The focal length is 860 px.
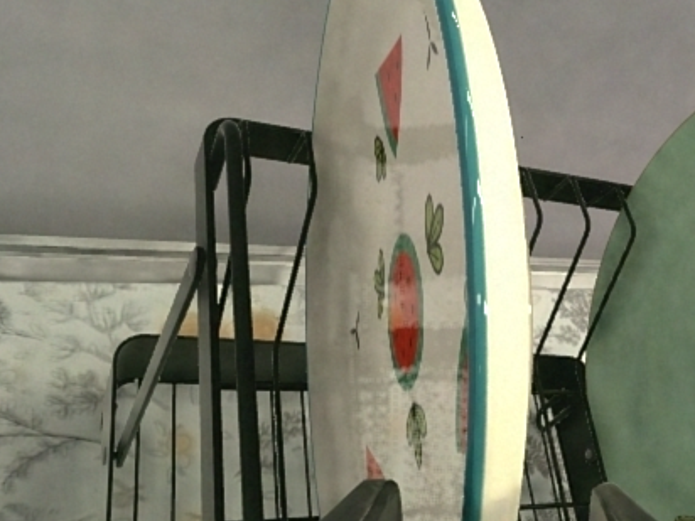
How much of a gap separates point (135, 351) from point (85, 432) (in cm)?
6.4

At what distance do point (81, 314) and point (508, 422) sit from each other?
1.429 ft

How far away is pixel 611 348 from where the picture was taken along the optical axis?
0.359 metres

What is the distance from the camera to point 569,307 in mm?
650

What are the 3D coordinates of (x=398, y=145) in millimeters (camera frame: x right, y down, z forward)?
(15, -31, 237)

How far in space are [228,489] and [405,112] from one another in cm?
33.0

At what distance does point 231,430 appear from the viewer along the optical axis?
20.49 inches

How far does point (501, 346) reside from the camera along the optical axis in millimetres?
131

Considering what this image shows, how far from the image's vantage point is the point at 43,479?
0.479 metres

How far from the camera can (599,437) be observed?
35.2 centimetres

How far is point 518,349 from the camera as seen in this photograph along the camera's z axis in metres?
0.135

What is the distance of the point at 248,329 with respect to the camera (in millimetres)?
239

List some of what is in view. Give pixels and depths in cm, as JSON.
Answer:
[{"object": "black dish rack", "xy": [267, 363], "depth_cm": 49.5}]

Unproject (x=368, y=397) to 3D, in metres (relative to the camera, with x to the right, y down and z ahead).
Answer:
(0.008, 0.044, 0.281)
